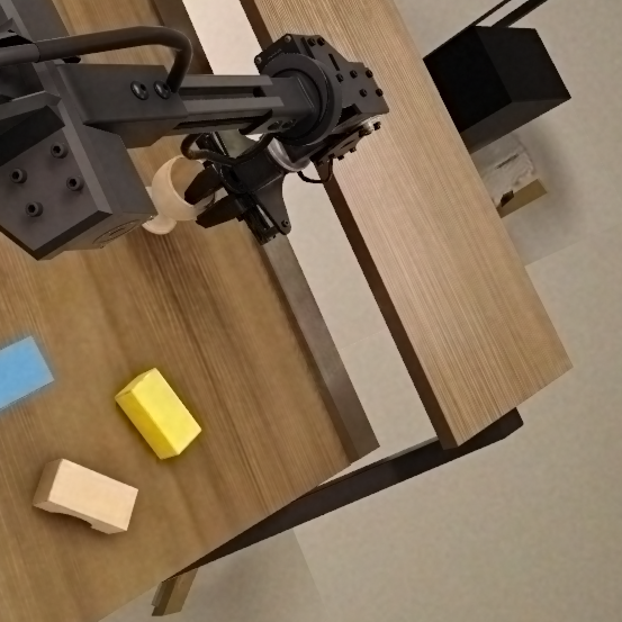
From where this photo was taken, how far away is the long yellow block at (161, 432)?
570 millimeters
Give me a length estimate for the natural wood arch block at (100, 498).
67 millimeters
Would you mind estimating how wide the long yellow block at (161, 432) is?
39 millimeters
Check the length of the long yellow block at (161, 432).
65 millimeters
